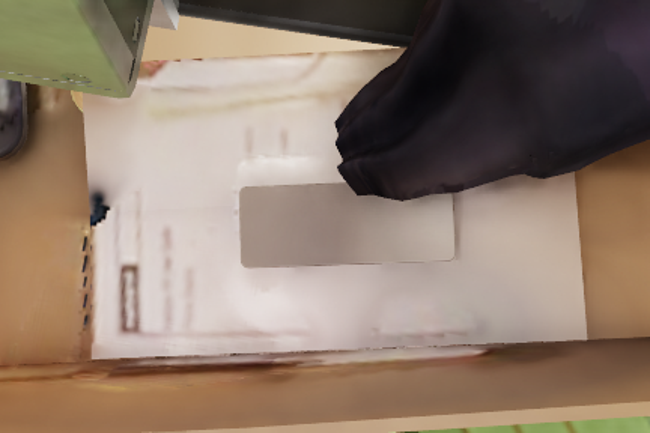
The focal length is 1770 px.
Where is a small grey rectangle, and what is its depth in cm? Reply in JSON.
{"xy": [270, 229], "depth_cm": 44.4}
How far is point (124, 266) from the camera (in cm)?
44.9
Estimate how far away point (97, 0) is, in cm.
27.1
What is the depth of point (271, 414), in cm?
39.1
